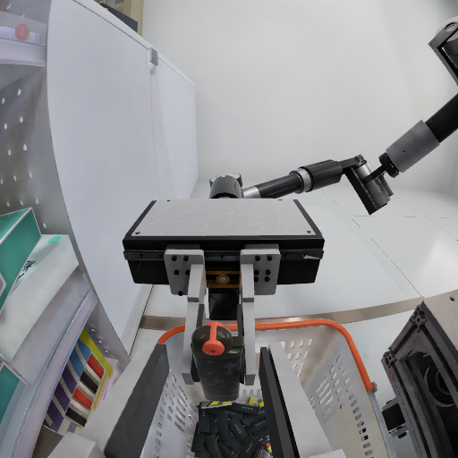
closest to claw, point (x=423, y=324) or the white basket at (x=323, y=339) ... point (x=423, y=324)
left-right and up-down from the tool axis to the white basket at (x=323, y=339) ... right 18 cm and down 19 cm
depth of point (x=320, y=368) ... 38 cm
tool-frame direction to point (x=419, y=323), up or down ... down
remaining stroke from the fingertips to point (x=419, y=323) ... 13 cm
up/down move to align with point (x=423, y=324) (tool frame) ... down 9 cm
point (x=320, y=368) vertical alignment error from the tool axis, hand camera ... down 27 cm
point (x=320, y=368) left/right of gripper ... right
